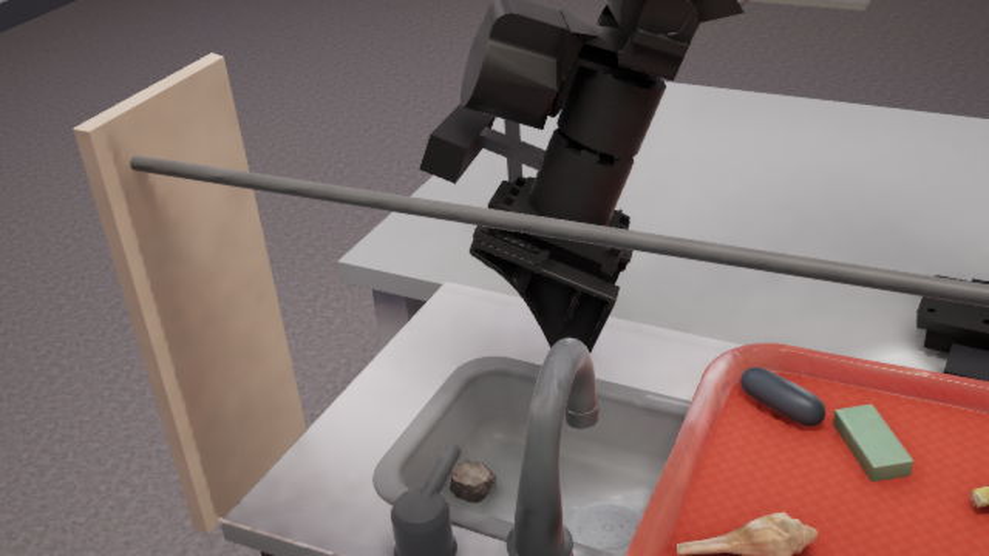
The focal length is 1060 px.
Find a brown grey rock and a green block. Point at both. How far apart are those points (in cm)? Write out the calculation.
Brown grey rock: at (476, 485), depth ≈ 80.1 cm
Green block: at (875, 433), depth ≈ 73.4 cm
Difference across the image ≈ 28.1 cm
Depth difference = 80.1 − 73.4 = 6.7 cm
Straight-line distance = √(difference across the image² + depth difference²) = √(28.1² + 6.7²) = 28.9 cm
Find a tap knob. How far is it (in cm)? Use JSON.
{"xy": [430, 536], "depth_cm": 66.5}
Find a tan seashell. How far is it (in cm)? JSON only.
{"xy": [754, 539], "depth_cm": 64.8}
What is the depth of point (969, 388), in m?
0.77
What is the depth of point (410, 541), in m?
0.67
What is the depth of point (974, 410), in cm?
76.8
